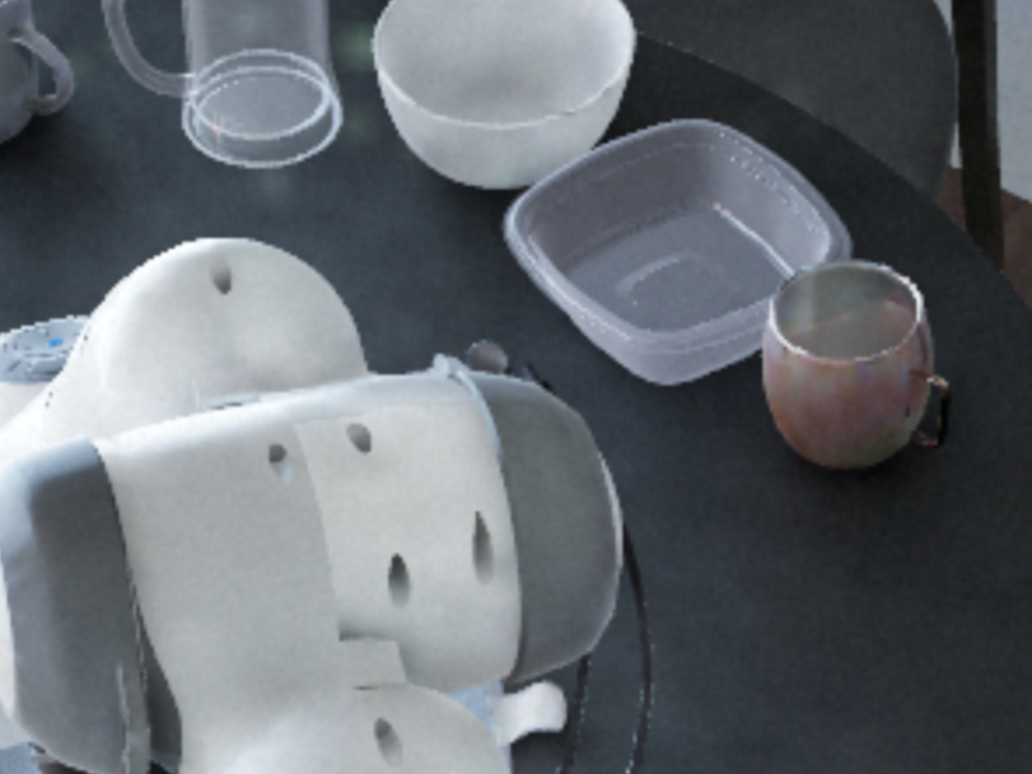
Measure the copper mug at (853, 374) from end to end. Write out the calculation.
Real size ≈ 11.6 cm
Edges: (824, 263), (876, 461)
Size in the image = √((876 − 824)² + (461 − 263)²) = 205 px
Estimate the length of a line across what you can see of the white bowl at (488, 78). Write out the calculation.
Real size ≈ 14.9 cm
Edges: (378, 73), (629, 73)
Size in the image = 629 − 378 = 251 px
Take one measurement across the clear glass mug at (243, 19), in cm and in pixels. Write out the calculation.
Real size ≈ 13.0 cm
Edges: (109, 32), (328, 12)
Size in the image = √((328 − 109)² + (32 − 12)²) = 220 px
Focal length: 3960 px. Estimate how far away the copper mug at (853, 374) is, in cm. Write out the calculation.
Distance from the camera = focal length × real size / size in the image = 3960 × 11.6 / 205 = 224.1 cm
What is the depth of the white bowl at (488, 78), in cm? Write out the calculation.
Distance from the camera = focal length × real size / size in the image = 3960 × 14.9 / 251 = 235.1 cm
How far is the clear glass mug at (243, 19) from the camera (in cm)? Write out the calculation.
Distance from the camera = focal length × real size / size in the image = 3960 × 13.0 / 220 = 234.0 cm
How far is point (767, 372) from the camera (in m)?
2.221
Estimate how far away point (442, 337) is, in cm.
232.6
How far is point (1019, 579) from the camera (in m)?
2.211
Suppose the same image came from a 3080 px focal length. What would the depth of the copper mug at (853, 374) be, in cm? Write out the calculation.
Distance from the camera = focal length × real size / size in the image = 3080 × 11.6 / 205 = 174.3 cm
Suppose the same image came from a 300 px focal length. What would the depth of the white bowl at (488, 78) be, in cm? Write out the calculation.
Distance from the camera = focal length × real size / size in the image = 300 × 14.9 / 251 = 17.8 cm
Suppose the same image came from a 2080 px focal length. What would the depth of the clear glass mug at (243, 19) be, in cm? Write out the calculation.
Distance from the camera = focal length × real size / size in the image = 2080 × 13.0 / 220 = 122.9 cm
